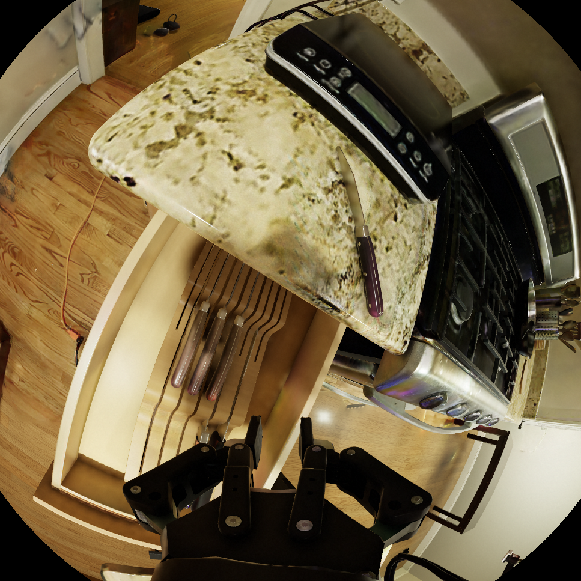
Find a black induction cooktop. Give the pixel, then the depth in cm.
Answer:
[363, 88], 21.2 cm

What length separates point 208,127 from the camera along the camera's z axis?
18.7cm

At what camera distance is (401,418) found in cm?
39.9

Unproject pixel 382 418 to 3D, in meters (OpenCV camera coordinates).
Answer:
(0.660, 0.929, 1.538)

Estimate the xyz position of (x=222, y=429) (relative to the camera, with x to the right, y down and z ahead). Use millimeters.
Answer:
(-91, 188, 288)

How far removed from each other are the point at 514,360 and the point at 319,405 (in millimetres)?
1027

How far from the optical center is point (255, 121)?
209mm

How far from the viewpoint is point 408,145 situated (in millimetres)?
245

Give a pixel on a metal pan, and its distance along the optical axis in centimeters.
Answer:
(523, 301), 49.2 centimeters

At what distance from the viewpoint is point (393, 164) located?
25.4cm

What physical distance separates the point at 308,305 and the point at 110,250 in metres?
0.969

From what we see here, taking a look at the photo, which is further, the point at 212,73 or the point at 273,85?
the point at 273,85

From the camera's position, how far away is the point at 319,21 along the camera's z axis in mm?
187

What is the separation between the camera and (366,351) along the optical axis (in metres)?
0.370

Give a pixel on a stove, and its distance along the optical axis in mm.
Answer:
[443,326], 290 mm

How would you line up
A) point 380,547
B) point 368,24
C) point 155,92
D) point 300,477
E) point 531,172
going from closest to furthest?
point 380,547 < point 300,477 < point 155,92 < point 368,24 < point 531,172

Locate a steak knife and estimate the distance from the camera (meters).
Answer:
(214, 336), 0.278 meters

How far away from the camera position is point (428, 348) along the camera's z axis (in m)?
0.283

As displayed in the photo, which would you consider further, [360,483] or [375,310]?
[375,310]

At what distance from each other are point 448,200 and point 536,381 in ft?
4.992

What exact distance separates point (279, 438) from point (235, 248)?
10.70 inches

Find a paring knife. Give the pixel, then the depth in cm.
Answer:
(372, 310), 24.4 cm
